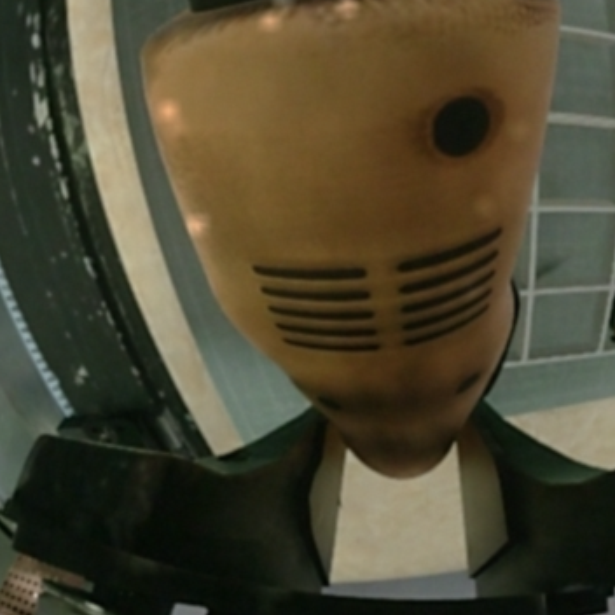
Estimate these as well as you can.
Query: Tell me how far into the scene the power screwdriver at <329, 131> sits, measured from the camera.
(A) 2.6 centimeters
(B) 4.4 centimeters
Result: (A)
Query: What distance is there between the power screwdriver at <329, 131> and the surface at <537, 472>?
(A) 6.6 centimeters
(B) 13.7 centimeters
(C) 3.2 centimeters
(D) 1.6 centimeters
Result: (A)
Query: Distance of the surface at <318, 563> from the lens?
(A) 9.5 centimeters
(B) 3.3 centimeters
(C) 5.6 centimeters
(D) 16.3 centimeters
Result: (A)
Query: Now determine: the surface at <262, 14> or the surface at <49, 313>, which is farther from the camera?
(A) the surface at <49, 313>
(B) the surface at <262, 14>
Result: (A)
Query: I want to know how far the surface at <334, 409> is from the camera.
(A) 9.5 centimeters
(B) 6.7 centimeters
Result: (B)
